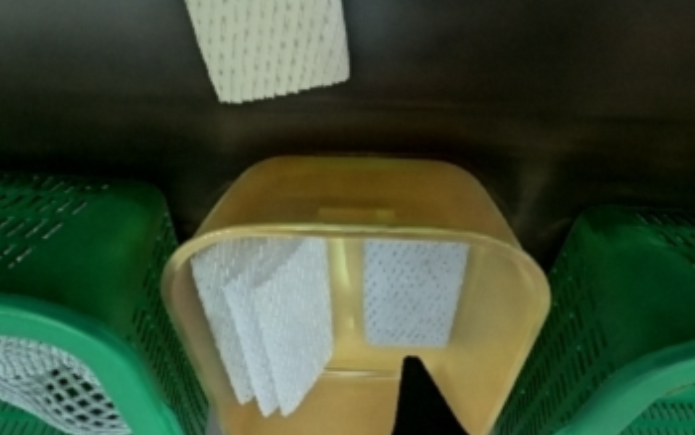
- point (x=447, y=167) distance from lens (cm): 18.9
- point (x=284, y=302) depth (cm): 21.3
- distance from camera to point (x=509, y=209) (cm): 22.2
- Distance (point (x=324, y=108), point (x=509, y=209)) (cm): 11.7
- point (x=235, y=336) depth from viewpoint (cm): 22.8
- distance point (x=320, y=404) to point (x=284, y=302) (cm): 16.3
